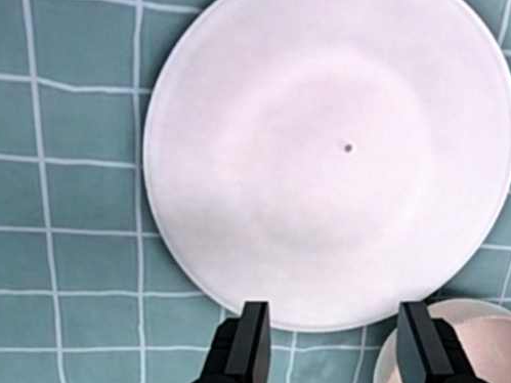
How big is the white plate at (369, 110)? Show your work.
True span ≈ 20.4 cm
Edge pixels: (191, 280), (466, 5)
Apparent span = √((466 − 191)² + (280 − 5)²) = 389 px
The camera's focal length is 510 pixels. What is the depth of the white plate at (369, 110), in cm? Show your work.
Depth = focal length × true span ÷ apparent span = 510 × 20.4 ÷ 389 = 26.7 cm
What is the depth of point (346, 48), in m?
0.262
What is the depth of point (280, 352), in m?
0.339
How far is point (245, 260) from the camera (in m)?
0.299
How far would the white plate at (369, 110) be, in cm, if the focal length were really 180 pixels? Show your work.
Depth = focal length × true span ÷ apparent span = 180 × 20.4 ÷ 389 = 9.4 cm
